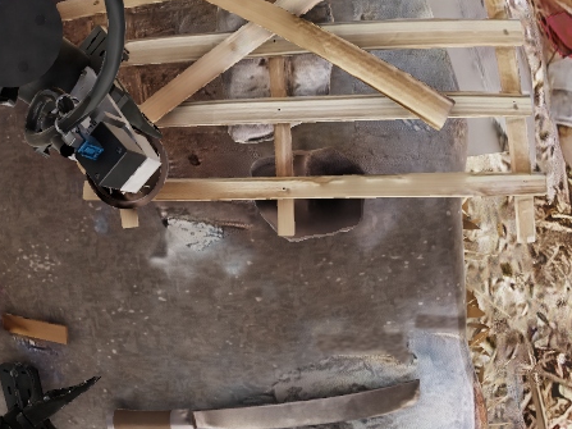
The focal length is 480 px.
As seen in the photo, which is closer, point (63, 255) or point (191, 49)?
point (191, 49)

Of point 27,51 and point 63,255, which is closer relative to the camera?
point 27,51

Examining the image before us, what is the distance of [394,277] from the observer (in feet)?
1.945

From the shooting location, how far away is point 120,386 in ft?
2.080

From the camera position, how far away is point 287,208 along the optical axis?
1.644 ft

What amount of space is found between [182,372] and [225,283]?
0.470 feet

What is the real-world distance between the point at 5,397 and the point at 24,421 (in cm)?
34.2

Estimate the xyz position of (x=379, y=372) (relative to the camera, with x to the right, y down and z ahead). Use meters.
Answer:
(0.126, 0.206, 0.605)

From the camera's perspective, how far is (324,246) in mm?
594

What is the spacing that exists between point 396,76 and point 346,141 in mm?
146

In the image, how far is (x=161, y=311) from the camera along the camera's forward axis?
0.616 m

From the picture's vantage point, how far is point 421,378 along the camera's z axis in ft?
1.979

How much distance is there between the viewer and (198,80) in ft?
1.567

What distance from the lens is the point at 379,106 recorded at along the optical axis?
473 millimetres

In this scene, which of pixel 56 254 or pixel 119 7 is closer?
pixel 119 7

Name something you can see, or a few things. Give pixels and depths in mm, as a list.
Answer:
- dark machete (282, 418): 607 mm

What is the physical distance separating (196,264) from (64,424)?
1.164 feet

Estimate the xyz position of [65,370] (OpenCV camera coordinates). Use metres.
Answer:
(-0.319, 0.241, 0.639)
